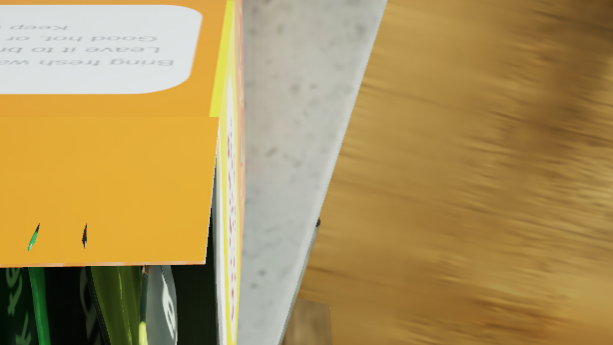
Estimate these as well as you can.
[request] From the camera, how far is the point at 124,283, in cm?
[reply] About 15.8cm from the camera.
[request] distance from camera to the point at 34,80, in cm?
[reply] Looks like 16.4cm.
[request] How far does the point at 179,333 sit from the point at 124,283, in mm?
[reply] Close to 15mm.
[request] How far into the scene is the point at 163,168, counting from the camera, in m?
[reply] Looks like 0.137m.
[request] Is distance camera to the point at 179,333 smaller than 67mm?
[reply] no
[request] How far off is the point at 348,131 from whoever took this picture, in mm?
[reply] Around 1266mm.
